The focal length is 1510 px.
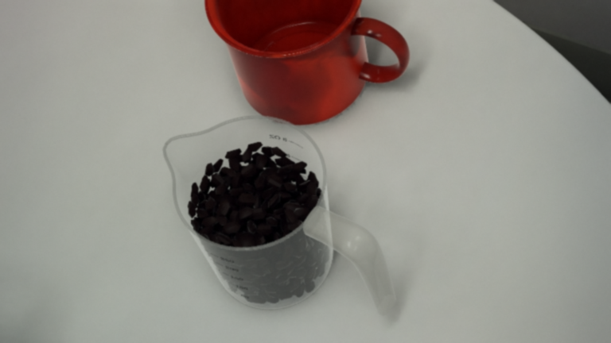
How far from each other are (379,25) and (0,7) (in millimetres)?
274

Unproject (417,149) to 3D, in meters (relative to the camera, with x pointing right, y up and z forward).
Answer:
(0.065, 0.013, 0.880)

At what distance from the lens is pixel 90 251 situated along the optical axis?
0.875 meters

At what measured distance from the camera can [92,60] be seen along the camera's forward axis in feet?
3.110

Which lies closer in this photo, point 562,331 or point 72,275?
point 562,331

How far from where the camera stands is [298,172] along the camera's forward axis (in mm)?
816

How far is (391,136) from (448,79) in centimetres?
5.1

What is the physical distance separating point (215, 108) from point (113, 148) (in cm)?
6.6

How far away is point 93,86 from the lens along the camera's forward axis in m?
0.937

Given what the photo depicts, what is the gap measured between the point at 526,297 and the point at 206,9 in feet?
0.787

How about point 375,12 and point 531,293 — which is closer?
point 531,293

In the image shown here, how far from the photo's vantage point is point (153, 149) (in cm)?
90.6

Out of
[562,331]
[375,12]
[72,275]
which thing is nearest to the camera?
[562,331]

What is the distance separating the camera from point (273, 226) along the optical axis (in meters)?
0.805

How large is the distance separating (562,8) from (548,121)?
0.763 meters

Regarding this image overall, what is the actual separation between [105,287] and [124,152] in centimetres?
9.1

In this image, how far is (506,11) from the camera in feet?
3.026

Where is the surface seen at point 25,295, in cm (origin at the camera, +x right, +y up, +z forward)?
(-16.0, -7.1, 86.6)

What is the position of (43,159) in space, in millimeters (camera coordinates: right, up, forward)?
(-158, 7, 914)

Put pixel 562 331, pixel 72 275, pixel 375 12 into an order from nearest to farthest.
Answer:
pixel 562 331
pixel 72 275
pixel 375 12

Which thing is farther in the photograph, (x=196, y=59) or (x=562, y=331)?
(x=196, y=59)

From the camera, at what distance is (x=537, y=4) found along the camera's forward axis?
1631 millimetres

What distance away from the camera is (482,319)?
818mm
